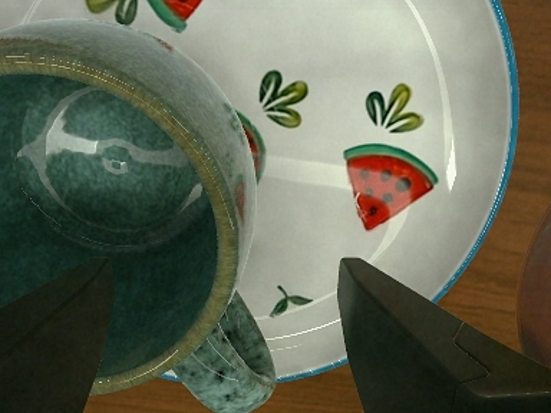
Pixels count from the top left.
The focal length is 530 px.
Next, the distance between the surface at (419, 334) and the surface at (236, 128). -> 8.2 centimetres
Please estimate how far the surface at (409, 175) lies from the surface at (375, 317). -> 12.4 centimetres
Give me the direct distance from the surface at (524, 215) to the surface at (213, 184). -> 20.2 centimetres
